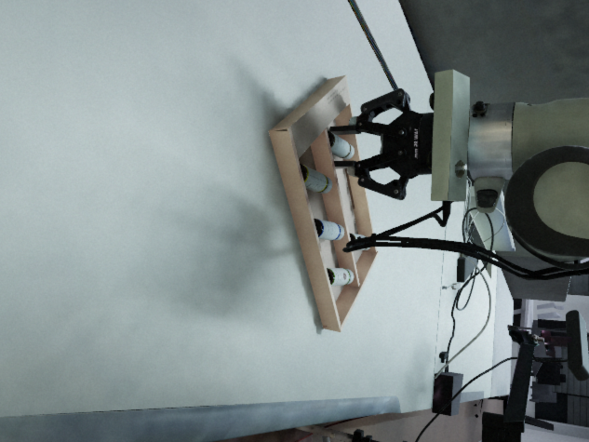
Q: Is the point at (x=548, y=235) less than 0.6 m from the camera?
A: yes
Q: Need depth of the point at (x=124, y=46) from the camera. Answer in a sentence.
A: Its depth is about 0.357 m.
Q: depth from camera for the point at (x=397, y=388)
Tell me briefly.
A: 0.996 m or so.
